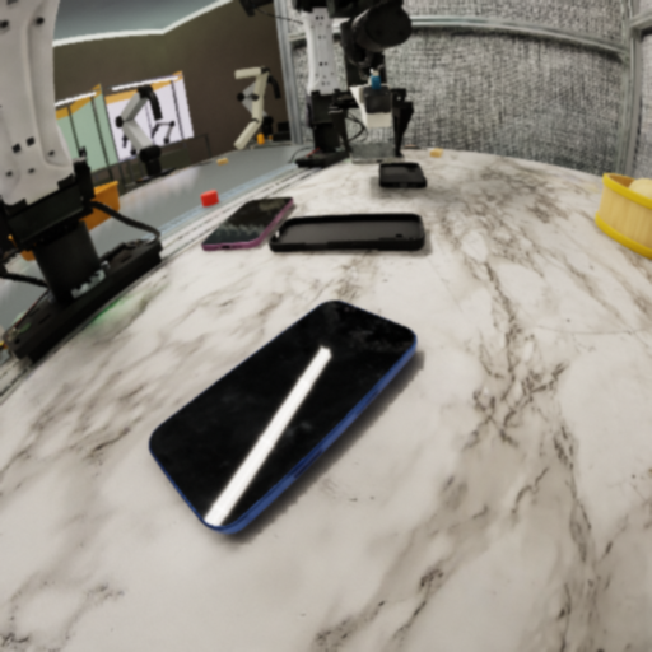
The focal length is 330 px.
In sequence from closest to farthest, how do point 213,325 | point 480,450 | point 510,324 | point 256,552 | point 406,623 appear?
point 406,623, point 256,552, point 480,450, point 510,324, point 213,325

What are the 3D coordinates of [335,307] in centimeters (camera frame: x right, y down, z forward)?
(0.6, -1.2, 21.2)

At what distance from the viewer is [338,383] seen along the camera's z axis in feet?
0.530

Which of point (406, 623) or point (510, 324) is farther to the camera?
point (510, 324)

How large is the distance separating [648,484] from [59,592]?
0.925 feet

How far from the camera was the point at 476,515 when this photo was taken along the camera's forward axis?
0.360 feet

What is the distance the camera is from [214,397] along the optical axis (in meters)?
0.163

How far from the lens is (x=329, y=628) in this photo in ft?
0.269

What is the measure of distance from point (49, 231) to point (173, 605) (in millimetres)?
301

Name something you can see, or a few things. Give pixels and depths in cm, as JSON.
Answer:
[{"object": "black phone case", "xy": [364, 234], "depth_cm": 31.8}]

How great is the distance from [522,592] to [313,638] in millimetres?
77

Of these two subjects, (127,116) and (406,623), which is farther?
(127,116)

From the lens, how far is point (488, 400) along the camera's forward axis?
0.154 m

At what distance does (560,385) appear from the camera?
153 mm

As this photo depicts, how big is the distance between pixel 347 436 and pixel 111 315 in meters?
0.239

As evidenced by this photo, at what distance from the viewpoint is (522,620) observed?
0.070 meters

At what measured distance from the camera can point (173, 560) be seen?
0.338 feet

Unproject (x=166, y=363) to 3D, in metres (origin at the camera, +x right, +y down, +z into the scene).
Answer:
(-0.105, 0.025, 0.201)
